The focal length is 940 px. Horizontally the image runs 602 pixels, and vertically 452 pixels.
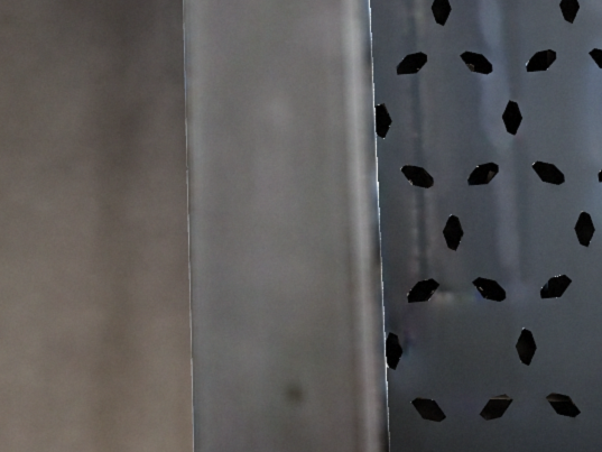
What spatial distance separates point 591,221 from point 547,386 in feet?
0.116

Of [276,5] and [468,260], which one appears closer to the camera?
[276,5]

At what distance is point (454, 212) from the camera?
19.5cm

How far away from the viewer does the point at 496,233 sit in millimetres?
195

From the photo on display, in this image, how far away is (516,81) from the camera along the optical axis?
7.84 inches

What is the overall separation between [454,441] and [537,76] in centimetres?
7.8

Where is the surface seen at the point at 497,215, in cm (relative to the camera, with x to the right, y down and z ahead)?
(4.0, -0.2, 19.5)

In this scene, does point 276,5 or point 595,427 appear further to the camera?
point 595,427

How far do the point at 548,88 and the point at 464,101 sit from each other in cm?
1.8

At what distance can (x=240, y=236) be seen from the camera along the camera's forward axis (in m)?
0.120

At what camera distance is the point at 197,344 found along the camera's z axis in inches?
4.66

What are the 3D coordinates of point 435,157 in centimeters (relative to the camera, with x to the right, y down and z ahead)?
(2.8, -1.4, 19.6)

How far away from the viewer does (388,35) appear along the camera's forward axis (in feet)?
0.651

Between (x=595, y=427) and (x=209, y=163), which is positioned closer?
(x=209, y=163)

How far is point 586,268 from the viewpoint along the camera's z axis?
0.641 feet

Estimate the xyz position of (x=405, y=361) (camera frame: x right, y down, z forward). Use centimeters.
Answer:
(2.1, 2.7, 19.1)

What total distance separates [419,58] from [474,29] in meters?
0.102

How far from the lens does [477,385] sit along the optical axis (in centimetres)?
19.1

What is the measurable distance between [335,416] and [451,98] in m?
0.098

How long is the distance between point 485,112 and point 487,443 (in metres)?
0.068

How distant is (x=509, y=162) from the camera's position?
0.197m
